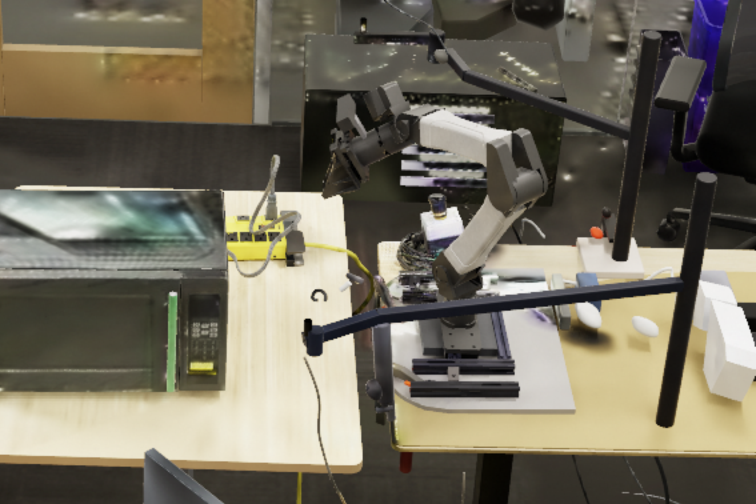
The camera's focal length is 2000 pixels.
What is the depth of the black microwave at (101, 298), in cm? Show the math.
Real size ~ 37.8 cm
Edge pixels: (101, 190), (101, 392)
Size in pixels = 392 - 190 = 202 px
Depth = focal length * real size / size in pixels = 2000 * 37.8 / 202 = 374.3 cm
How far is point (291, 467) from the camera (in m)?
3.46
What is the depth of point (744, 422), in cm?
363.4
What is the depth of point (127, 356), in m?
3.52
